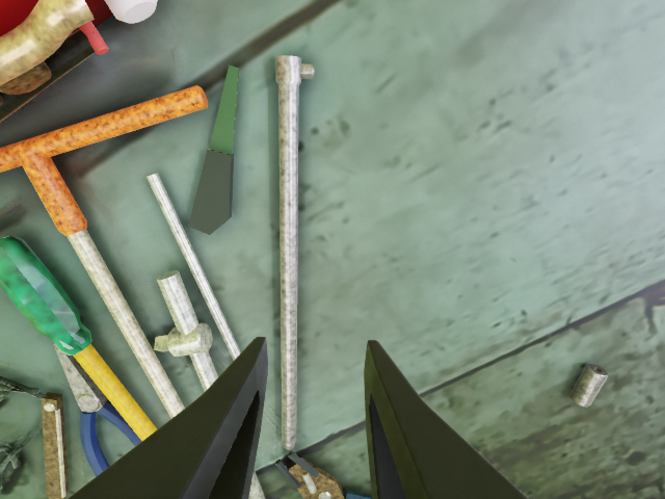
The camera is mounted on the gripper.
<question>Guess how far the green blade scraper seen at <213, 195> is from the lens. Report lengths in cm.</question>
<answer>around 20.8 cm</answer>
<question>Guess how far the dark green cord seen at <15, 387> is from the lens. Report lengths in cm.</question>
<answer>around 24.6 cm</answer>
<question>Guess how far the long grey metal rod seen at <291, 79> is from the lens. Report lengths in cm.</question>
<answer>around 18.5 cm</answer>
